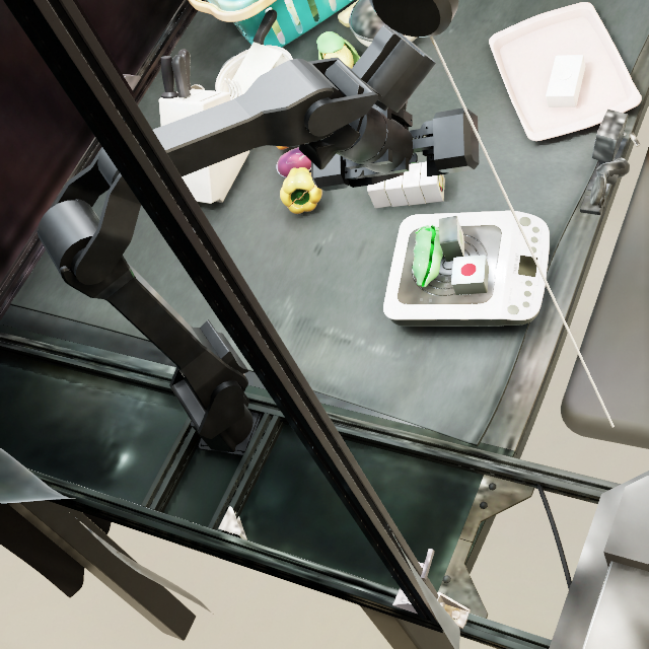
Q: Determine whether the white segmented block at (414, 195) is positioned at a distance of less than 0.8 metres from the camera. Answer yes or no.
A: no
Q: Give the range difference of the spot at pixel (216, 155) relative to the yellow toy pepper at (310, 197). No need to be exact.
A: approx. -0.4 metres
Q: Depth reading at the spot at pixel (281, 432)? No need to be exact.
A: approx. 1.3 metres
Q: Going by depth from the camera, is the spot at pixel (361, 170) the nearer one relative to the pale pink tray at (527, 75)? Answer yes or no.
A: yes
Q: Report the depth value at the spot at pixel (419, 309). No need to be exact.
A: approx. 1.3 metres
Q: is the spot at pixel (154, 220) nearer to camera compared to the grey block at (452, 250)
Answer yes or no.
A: yes
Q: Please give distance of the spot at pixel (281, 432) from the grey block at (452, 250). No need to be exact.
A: approx. 0.3 metres
